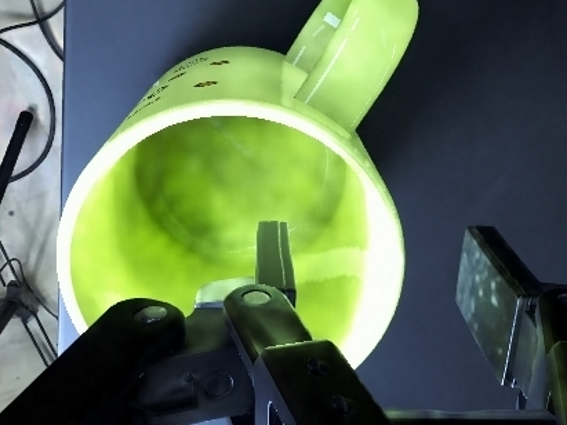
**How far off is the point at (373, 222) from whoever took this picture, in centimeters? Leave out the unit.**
19.1

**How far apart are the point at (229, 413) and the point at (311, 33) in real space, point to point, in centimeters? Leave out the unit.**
13.9

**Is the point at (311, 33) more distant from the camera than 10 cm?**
Yes

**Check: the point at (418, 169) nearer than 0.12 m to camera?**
No

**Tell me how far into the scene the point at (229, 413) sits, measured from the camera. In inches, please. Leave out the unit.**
4.9

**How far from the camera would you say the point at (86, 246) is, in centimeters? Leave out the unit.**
18.1

